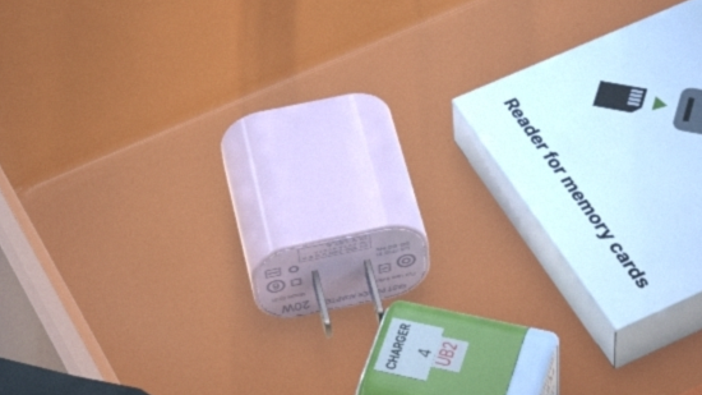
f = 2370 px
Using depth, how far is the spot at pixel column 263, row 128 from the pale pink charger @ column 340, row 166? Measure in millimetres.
23mm
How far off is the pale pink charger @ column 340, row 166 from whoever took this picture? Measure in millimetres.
565mm
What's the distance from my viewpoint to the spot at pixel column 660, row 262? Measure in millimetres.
556mm
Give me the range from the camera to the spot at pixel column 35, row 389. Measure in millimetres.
250mm
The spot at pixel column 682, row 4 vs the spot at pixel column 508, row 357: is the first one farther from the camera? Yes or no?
yes
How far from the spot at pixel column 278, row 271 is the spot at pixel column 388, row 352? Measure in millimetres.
44mm
